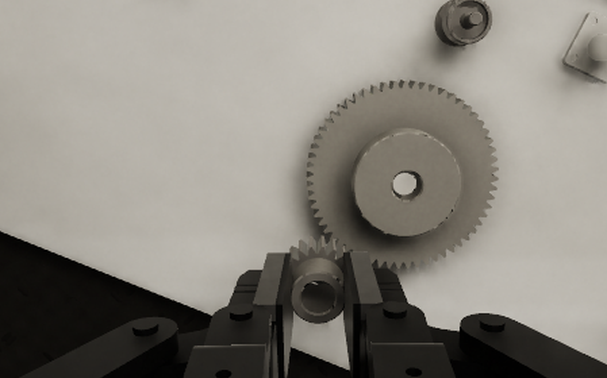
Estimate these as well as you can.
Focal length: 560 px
Tell me the distance between the camera and the grey disc near <348, 172>.
183 millimetres
Tell me the distance between the camera and the small grey gear near <327, 266>.
156 millimetres
Tell me the distance between the camera and the small dark cylinder near <463, 30>.
168 millimetres
Tell me the distance between the camera and the surface at <536, 177>.
192 millimetres
Tell me the distance between the camera and the surface at <565, 114>.
187 millimetres
Tell me the distance between the camera and the surface at <180, 316>.
215 millimetres
How far apart are the small dark cylinder near <463, 30> and the small grey gear near <327, 266> in real space, point to point?
82 millimetres
I need the actual distance from the surface at <429, 299> to the grey disc near <348, 172>, not the on-screen one.
59 millimetres
